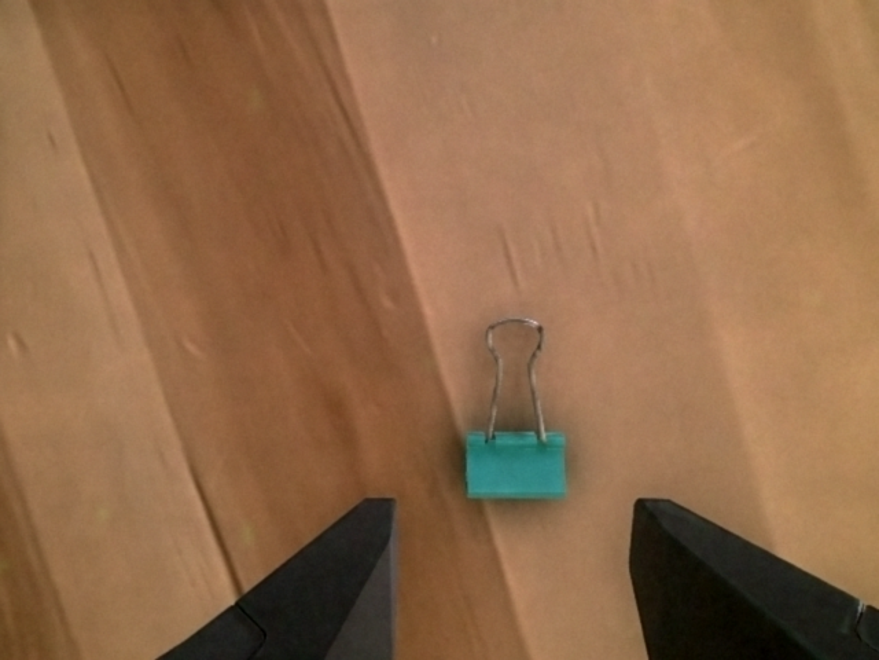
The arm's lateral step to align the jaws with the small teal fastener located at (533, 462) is 0.5 cm to the right.
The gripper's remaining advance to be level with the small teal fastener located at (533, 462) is 2.4 cm.
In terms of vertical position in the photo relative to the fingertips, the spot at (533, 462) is further up.
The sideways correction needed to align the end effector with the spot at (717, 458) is 3.6 cm to the right.
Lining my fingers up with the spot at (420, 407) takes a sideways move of 1.2 cm to the left.
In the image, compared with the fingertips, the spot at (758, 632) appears lower.
